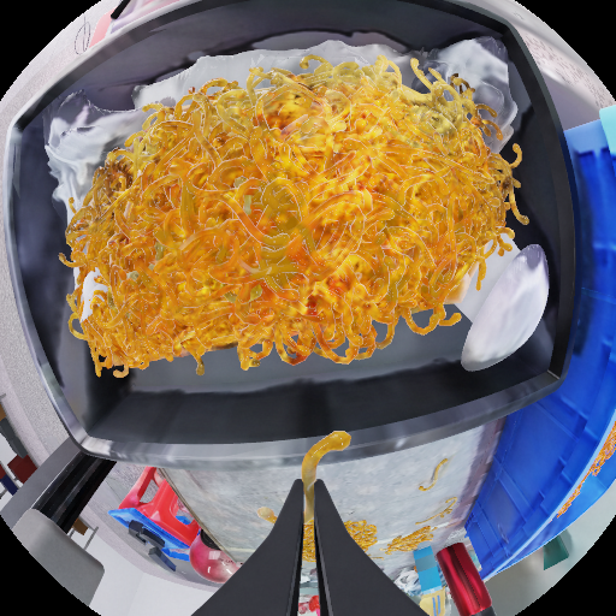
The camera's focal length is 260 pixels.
[request] In this image, which is closer: point (x=576, y=372) or the tangled yellow-orange strands located at (x=436, y=98)?
1: point (x=576, y=372)
2: the tangled yellow-orange strands located at (x=436, y=98)
[reply] 2
[request] How far into the scene is point (x=398, y=289), counting from the camera?
1: 13.5 centimetres
2: 19.5 centimetres
[reply] 1
[request] I want to know how far point (x=63, y=195) is from the camera.
1: 13.1 centimetres
2: 23.6 centimetres
3: 42.4 centimetres
[reply] 1
[request] distance camera point (x=188, y=213)
1: 11.8 centimetres
2: 5.8 centimetres
[reply] 1
[request] From the camera, how far is point (x=254, y=289)?
1: 12.9 centimetres
2: 30.6 centimetres
3: 8.4 centimetres
4: 19.9 centimetres
[reply] 1
[request] How far away does point (x=57, y=172) sit from the point where this was shot?
1: 21.7 centimetres
2: 12.2 centimetres
[reply] 2
[request] How far into the scene is point (x=158, y=449), counting from the camera?
1: 6.9 centimetres
2: 1.8 centimetres
3: 3.6 centimetres
4: 13.5 centimetres
[reply] 4
[request] how far apart point (x=398, y=289) and the tangled yellow-orange strands located at (x=436, y=98)
1: 12.6 centimetres
2: 18.5 centimetres
[reply] 1
